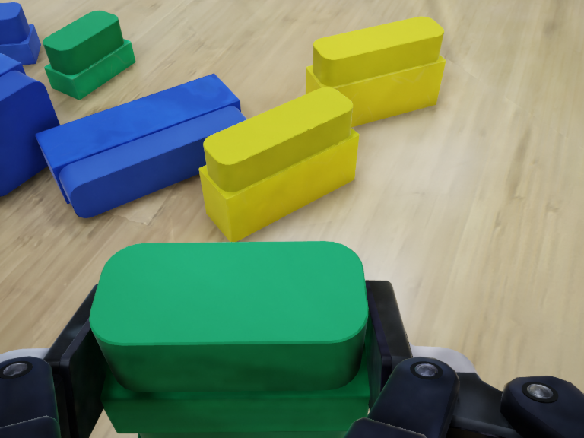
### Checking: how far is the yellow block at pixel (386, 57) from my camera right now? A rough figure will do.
38cm

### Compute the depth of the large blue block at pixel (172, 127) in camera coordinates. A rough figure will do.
36cm

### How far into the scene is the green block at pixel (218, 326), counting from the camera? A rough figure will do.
12cm

